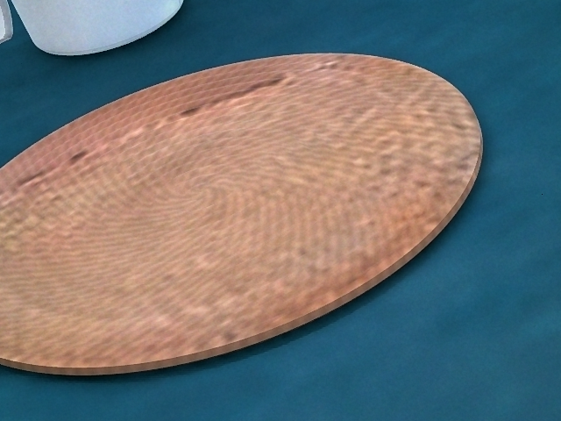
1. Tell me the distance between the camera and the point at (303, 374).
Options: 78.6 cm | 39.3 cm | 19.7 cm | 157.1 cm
39.3 cm
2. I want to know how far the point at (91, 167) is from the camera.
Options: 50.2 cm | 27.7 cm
50.2 cm
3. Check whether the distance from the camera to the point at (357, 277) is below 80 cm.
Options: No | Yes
Yes
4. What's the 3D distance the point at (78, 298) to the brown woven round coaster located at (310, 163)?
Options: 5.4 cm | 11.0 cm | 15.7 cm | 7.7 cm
7.7 cm
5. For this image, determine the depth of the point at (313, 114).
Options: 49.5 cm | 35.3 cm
49.5 cm
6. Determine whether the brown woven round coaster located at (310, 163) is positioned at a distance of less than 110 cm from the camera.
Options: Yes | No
Yes
